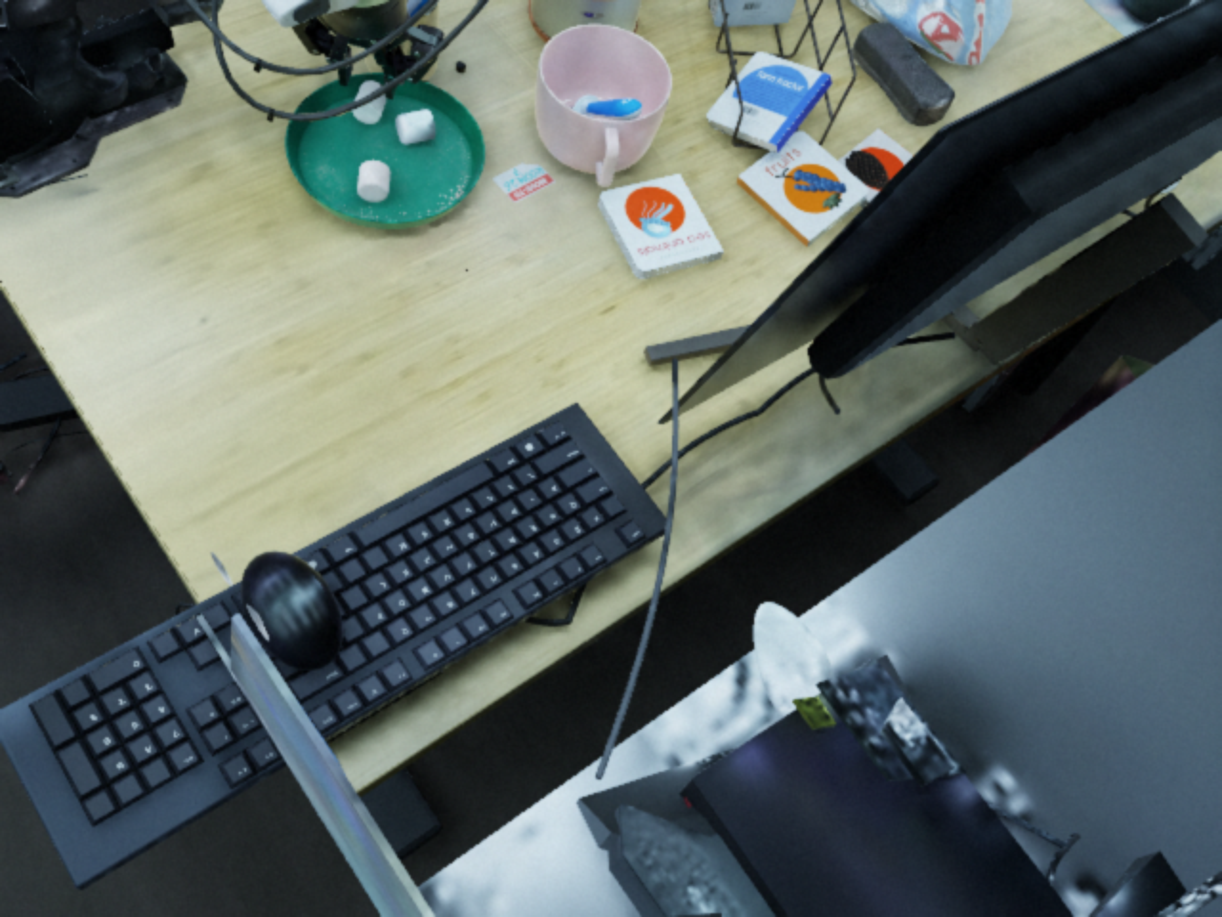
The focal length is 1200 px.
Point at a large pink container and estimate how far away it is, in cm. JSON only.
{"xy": [629, 65], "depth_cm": 119.1}
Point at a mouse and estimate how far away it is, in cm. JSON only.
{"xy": [283, 583], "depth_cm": 82.6}
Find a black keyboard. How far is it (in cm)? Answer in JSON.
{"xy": [417, 564], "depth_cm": 88.3}
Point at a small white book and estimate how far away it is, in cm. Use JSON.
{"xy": [812, 190], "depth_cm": 119.8}
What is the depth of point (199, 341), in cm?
102.2
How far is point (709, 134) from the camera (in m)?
1.237
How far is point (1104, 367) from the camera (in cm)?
216.7
